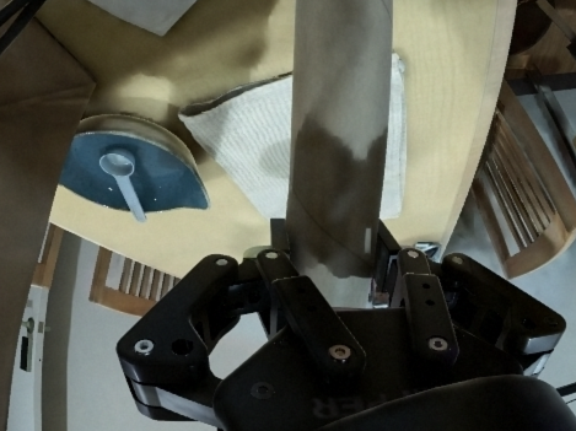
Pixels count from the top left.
How far does the measuring spoon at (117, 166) sit to either side of the jaws? Give it in inches.
left: 8.3 inches
What's the remaining forward stroke to the measuring spoon? Give it in inches.
8.2 inches
